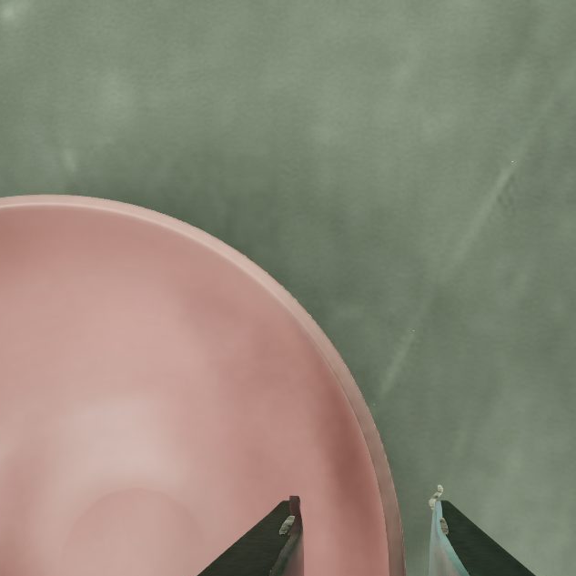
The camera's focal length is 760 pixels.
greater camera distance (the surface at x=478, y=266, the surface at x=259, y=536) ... surface at x=478, y=266
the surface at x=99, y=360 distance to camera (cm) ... 20.1
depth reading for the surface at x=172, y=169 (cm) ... 24.0
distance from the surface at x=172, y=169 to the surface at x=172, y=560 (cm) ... 11.6
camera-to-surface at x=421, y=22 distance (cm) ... 24.2
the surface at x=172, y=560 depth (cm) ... 19.6
